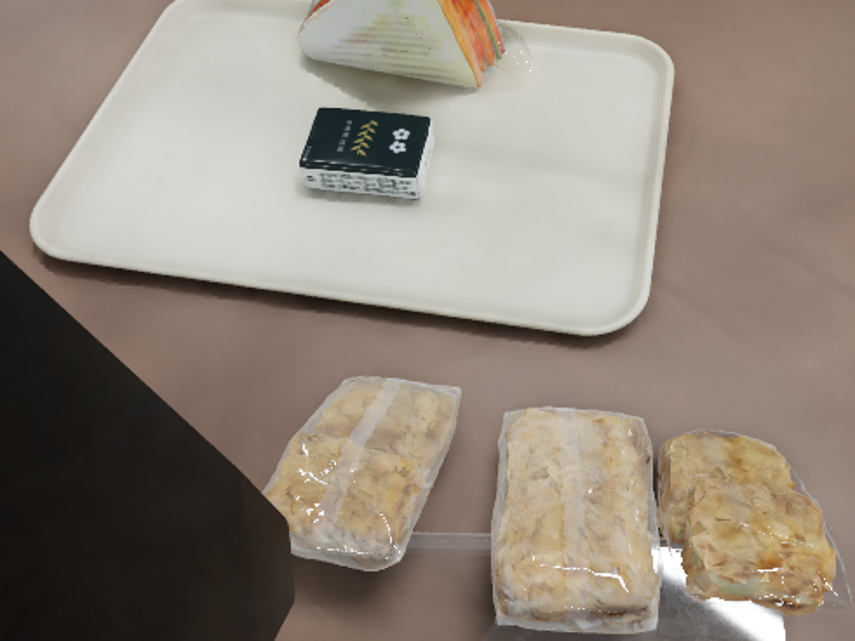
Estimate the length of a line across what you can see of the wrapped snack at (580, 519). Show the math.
Physical size ≈ 7.3 cm
Edge pixels: (493, 519), (656, 519)
Size in the image = 656 - 493 = 163 px
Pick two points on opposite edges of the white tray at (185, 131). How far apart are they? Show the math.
Physical size ≈ 38.4 cm
Edge pixels: (90, 120), (661, 191)
Size in the image = √((661 - 90)² + (191 - 120)²) = 575 px
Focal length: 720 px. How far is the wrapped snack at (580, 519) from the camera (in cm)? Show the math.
Depth = focal length · physical size / size in the image = 720 · 7.3 / 163 = 32.2 cm
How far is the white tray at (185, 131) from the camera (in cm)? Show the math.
Depth = focal length · physical size / size in the image = 720 · 38.4 / 575 = 48.1 cm
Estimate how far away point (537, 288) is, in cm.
43.0
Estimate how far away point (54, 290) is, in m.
0.433
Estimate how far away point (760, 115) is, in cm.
50.7
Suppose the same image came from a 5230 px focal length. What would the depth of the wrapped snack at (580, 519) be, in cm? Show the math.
Depth = focal length · physical size / size in the image = 5230 · 7.3 / 163 = 234.2 cm
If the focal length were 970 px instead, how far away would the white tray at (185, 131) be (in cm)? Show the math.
Depth = focal length · physical size / size in the image = 970 · 38.4 / 575 = 64.8 cm
